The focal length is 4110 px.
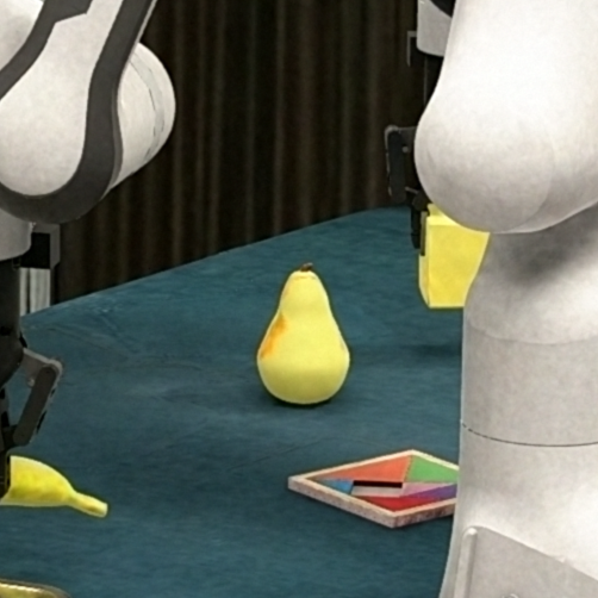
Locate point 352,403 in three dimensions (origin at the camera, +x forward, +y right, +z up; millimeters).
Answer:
(3216, 41, -82)

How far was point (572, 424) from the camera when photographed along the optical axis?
2.553m

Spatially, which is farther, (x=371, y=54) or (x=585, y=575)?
(x=371, y=54)

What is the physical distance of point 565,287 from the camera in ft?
8.374

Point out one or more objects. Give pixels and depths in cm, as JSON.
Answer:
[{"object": "tangram board", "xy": [428, 512], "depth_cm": 292.3}, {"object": "orange triangle tile", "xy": [382, 472], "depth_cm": 300.7}, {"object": "yellow pear", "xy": [316, 353], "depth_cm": 318.2}]

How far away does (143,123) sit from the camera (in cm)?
259.8

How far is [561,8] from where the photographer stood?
8.113 feet

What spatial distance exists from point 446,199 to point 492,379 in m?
0.145

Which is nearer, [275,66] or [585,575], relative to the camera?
[585,575]

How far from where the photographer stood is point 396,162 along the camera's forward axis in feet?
10.805

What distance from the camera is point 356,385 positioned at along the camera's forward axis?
3267 mm

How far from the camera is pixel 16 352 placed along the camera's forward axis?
2.697 meters

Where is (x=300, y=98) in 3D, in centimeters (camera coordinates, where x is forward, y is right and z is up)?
(416.5, 0.2, 20.3)

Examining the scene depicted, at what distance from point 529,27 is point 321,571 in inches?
19.83

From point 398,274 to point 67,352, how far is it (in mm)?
386

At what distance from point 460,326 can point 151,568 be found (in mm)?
693

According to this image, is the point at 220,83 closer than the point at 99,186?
No

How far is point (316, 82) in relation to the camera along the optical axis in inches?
163.57
